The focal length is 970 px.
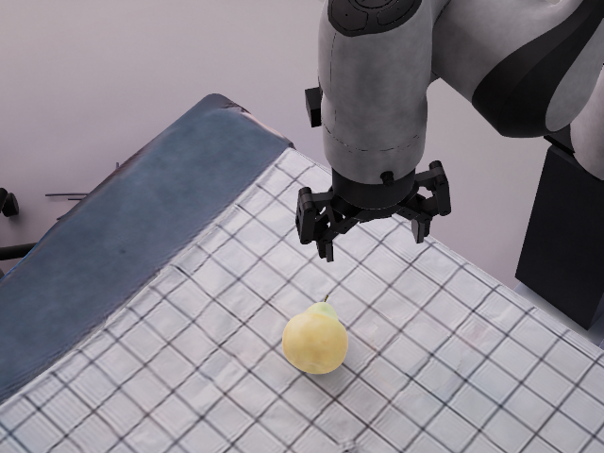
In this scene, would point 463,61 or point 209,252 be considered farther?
point 209,252

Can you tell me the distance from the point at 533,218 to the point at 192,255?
512 millimetres

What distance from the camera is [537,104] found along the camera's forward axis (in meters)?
0.703

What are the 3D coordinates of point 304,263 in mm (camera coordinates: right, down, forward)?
(3, 46, 1184)

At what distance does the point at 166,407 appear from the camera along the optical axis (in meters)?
1.088

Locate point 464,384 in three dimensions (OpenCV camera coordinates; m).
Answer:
(0.183, 0.178, 1.085)

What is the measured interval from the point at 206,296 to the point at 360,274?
0.189 m

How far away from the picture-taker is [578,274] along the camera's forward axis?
140.1 cm

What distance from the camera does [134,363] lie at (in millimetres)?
1120

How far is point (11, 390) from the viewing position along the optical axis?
1.112 metres

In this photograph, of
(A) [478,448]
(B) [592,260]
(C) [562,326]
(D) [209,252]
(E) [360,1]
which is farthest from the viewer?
(B) [592,260]

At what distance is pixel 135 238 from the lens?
1217 millimetres

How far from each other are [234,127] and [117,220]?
20.7cm

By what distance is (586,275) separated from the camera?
138.8cm

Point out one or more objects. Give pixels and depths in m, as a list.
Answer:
- yellow fruit (324,332): 1.051 m

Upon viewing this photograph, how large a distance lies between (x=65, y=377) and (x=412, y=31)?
637 mm

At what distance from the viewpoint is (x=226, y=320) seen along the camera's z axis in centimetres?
114.6

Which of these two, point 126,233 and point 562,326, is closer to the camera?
point 562,326
